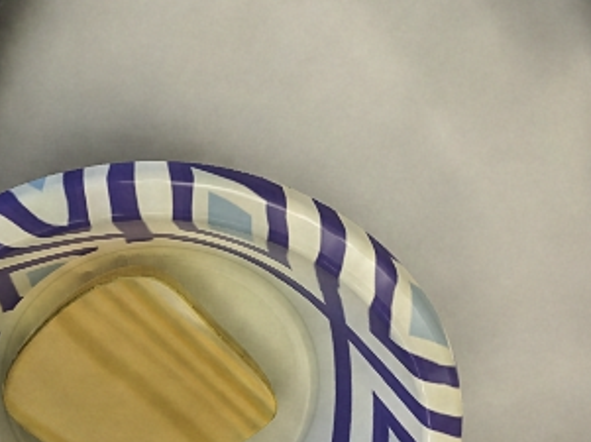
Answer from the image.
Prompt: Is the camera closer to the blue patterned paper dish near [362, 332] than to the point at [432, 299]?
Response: yes

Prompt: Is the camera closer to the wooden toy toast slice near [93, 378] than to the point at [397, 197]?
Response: yes

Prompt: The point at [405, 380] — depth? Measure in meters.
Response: 0.123 meters

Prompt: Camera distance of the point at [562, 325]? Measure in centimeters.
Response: 17.3 centimeters

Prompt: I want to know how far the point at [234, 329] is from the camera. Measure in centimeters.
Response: 14.4 centimeters

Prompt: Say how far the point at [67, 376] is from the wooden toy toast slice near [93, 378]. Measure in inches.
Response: 0.3 inches

